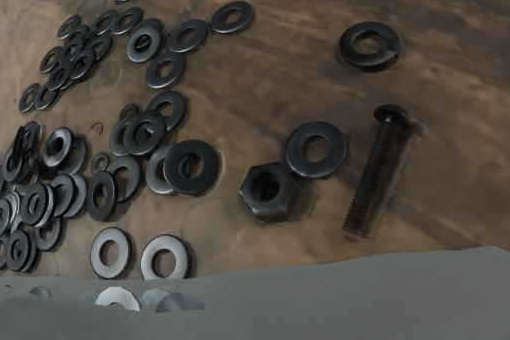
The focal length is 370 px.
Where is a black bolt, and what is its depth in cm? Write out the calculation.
Pixel: (385, 146)
Edges: (354, 234), (397, 105)
Size in pixels = √((397 − 354)² + (234 − 105)²) = 136 px
Physical size ≈ 3.2 cm
Distance = focal length × physical size / size in pixels = 370 × 3.2 / 136 = 8.7 cm
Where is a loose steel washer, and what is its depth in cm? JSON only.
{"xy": [132, 127], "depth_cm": 11.1}
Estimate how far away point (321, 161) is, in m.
0.09
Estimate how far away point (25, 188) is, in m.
0.12
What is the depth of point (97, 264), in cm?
9.4
